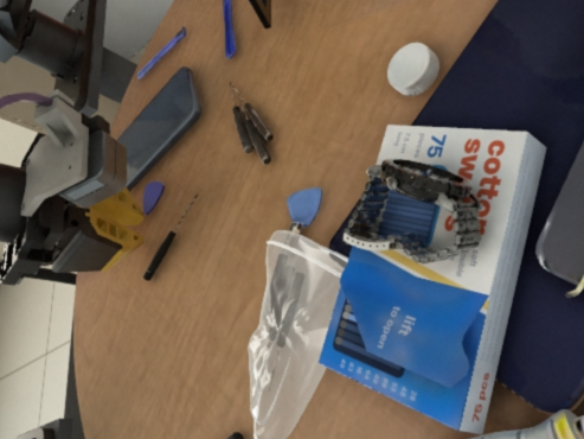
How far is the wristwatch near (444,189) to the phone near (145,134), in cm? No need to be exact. Approximately 37 cm
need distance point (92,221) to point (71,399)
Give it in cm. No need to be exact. Approximately 79 cm
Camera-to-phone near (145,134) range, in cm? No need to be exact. Approximately 54 cm
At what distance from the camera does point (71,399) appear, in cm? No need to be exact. Approximately 110 cm
